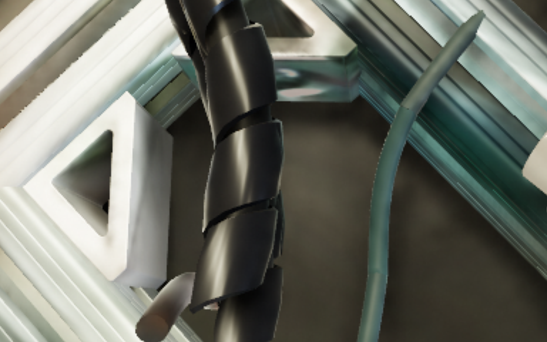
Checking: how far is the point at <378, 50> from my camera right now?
Seen from the camera, the point at <378, 50> lies at a depth of 16.0 centimeters.
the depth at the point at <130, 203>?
The point at <130, 203> is at a depth of 16.7 centimeters.
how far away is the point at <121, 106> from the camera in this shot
The depth of the point at <121, 106> is 17.2 centimeters.
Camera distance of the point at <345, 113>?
The camera's distance to the point at <345, 113> comes out to 19.7 centimeters.
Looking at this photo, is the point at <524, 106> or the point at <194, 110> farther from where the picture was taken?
Measured from the camera, the farther of the point at <524, 106> and the point at <194, 110> is the point at <194, 110>.
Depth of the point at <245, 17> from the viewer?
The range from the camera to the point at <245, 17> is 11.1 centimeters.
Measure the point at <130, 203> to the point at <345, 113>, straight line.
The point at <130, 203> and the point at <345, 113> sit about 7.4 centimeters from each other.
